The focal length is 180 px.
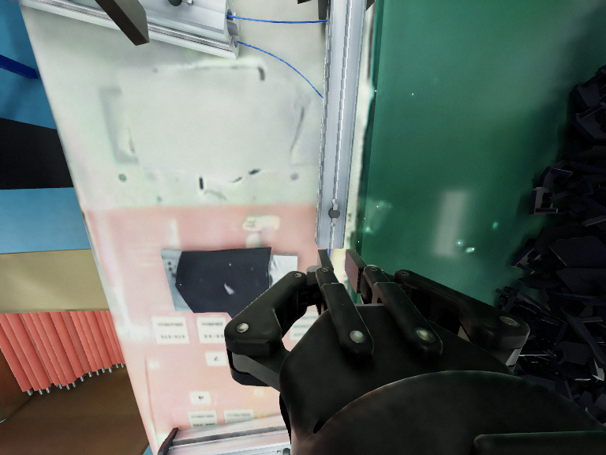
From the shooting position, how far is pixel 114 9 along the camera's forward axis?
8.7 cm

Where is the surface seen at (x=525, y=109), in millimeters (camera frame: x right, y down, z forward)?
(257, -136, 213)

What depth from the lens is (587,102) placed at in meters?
0.197

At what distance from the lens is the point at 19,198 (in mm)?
899

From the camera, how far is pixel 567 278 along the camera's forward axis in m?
0.209

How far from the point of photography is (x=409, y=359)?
0.067 m

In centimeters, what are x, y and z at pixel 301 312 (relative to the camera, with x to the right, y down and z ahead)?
(-0.1, 5.5, 11.9)

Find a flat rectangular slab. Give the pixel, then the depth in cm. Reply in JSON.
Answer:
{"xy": [170, 267], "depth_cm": 23.3}

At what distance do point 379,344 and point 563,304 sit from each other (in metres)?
0.368

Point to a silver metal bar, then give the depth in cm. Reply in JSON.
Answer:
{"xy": [336, 112], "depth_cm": 16.8}

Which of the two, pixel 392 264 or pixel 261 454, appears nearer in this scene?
pixel 392 264

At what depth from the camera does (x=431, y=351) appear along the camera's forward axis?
0.065 m

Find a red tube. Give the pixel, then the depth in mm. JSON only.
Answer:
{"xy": [74, 363], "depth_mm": 470}

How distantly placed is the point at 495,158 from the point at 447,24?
15.6 cm

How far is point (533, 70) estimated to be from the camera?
0.203m

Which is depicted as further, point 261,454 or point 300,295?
point 261,454

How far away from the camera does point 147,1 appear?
14.5 centimetres

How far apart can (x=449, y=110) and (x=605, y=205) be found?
0.189m

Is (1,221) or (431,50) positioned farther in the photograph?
(1,221)

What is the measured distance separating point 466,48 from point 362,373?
0.315 meters
